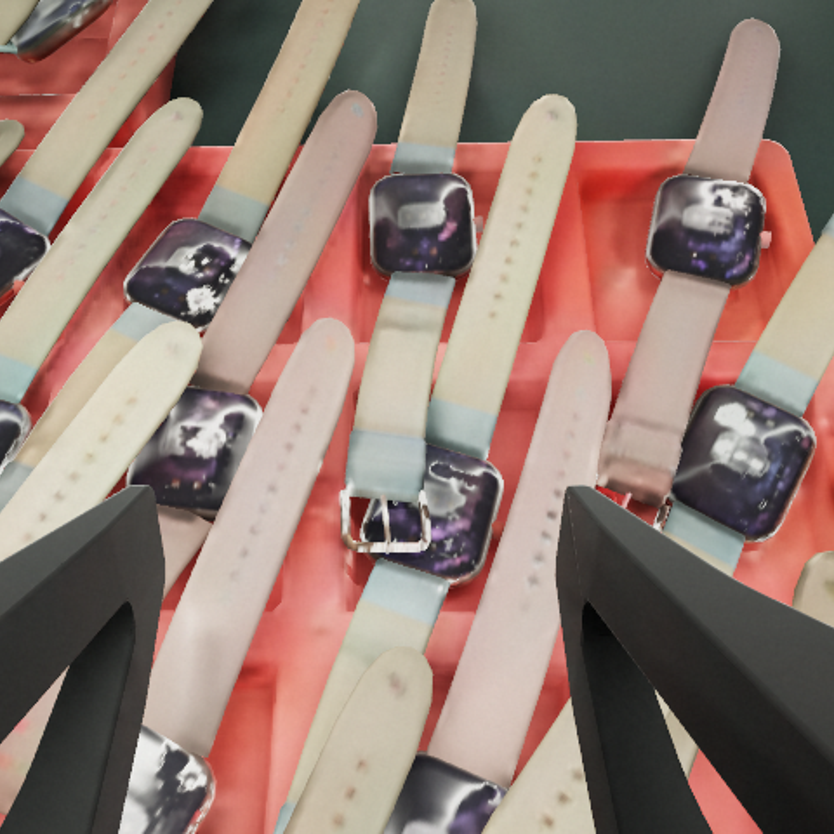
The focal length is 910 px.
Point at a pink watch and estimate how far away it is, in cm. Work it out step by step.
Position in the image: (720, 230)
Edge pixels: (644, 251), (741, 287)
Size in pixels = √((741 - 644)² + (287 - 251)²) = 103 px
Actual size ≈ 3.2 cm
Distance from the camera = focal length × actual size / size in pixels = 910 × 3.2 / 103 = 28.3 cm
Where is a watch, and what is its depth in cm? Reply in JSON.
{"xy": [33, 40], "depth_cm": 32.9}
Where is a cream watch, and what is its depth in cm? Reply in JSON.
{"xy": [515, 225], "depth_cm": 28.7}
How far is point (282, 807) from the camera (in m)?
0.211
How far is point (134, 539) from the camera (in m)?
0.101
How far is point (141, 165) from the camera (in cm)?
30.7
